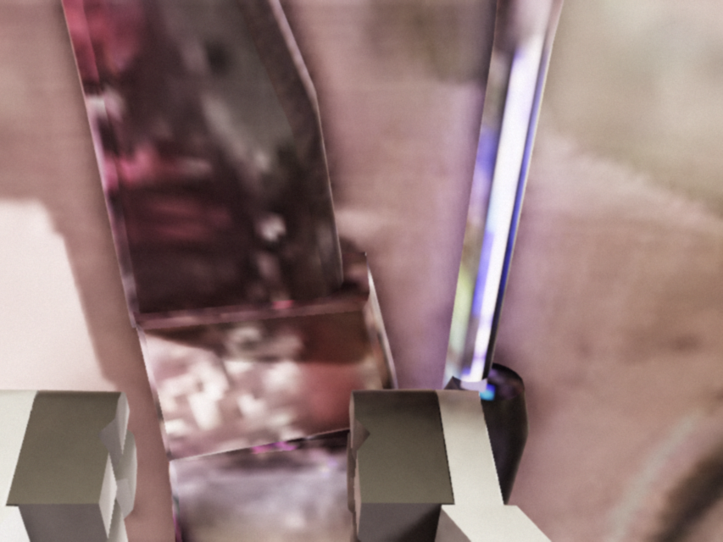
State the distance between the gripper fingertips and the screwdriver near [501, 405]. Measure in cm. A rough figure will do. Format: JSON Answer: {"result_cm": 4}
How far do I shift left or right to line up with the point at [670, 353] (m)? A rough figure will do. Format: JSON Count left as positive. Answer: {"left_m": -0.06}
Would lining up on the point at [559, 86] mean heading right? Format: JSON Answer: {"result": true}
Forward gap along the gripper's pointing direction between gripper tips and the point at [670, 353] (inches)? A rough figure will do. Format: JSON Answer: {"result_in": 1}
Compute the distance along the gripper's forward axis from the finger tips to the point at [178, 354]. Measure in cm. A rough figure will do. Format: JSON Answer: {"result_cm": 1}
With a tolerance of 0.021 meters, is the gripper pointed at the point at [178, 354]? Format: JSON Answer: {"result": true}
